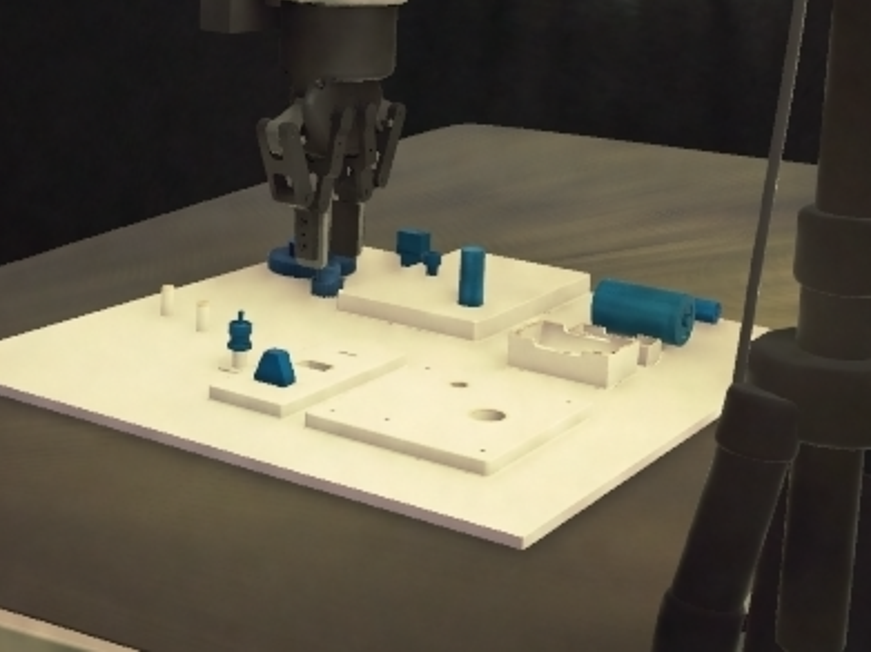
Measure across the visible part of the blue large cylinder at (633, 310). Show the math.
Real span ≈ 6.5 cm
Opposite edges: (592, 302), (694, 322)
Span in pixels = √((694 - 592)² + (322 - 302)²) = 104 px
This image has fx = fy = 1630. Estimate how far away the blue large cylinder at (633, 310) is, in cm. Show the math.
Depth = focal length · real span / span in pixels = 1630 · 6.5 / 104 = 101.9 cm
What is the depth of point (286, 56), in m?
1.04
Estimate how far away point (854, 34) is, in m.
0.49
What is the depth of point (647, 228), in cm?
136.1
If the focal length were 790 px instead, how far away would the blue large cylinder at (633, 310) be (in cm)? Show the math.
Depth = focal length · real span / span in pixels = 790 · 6.5 / 104 = 49.4 cm
